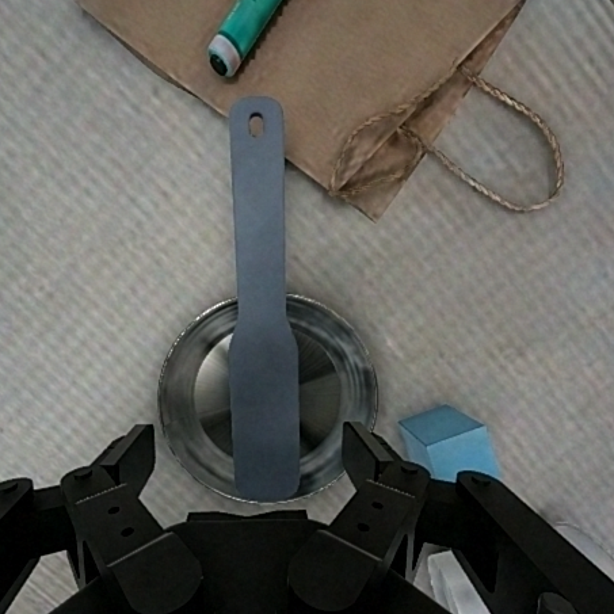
[request] Pixel [531, 163] is how far from the gray spatula at [263, 353] (inches)? Just the number.
[reply] 7.9
[request] Is the gray spatula at [263, 353] at a shallower depth than pixel [49, 549]?
[reply] No
[request] Pixel [531, 163]: less than 20in from camera?
[reply] Yes
[request] Determine whether pixel [555, 571] or pixel [370, 229] is closer to the camera.
[reply] pixel [555, 571]
